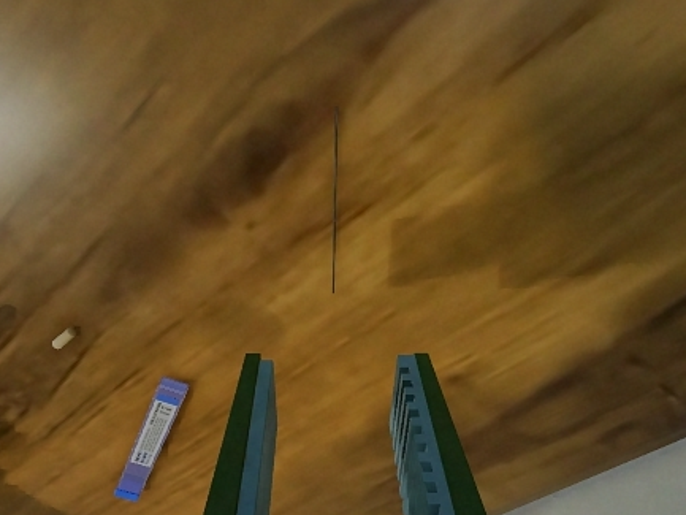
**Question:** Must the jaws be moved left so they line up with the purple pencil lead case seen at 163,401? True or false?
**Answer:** True.

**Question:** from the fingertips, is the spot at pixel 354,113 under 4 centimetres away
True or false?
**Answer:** False.

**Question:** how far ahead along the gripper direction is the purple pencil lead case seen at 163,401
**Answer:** About 4.2 centimetres, forward only.

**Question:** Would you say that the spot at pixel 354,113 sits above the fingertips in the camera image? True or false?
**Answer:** True.

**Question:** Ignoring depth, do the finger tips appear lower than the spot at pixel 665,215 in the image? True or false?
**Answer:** True.

